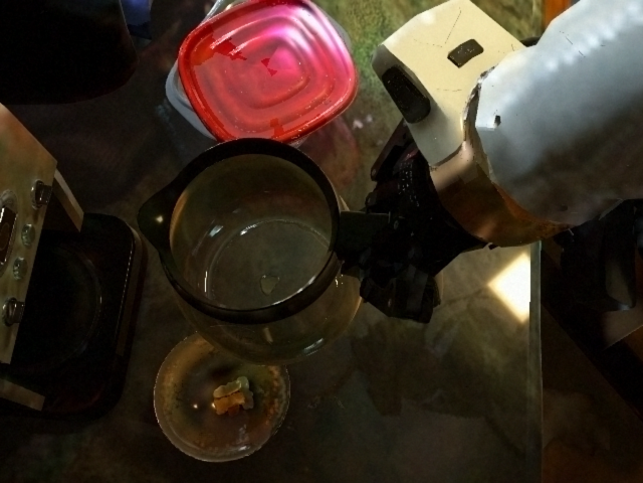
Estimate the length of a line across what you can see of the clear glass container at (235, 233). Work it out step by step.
True span ≈ 17.4 cm
Edge pixels: (168, 184), (352, 318)
Span in the image = √((352 − 168)² + (318 − 184)²) = 228 px
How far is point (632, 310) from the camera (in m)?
1.275
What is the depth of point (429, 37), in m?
0.391
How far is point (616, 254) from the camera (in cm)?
44.5
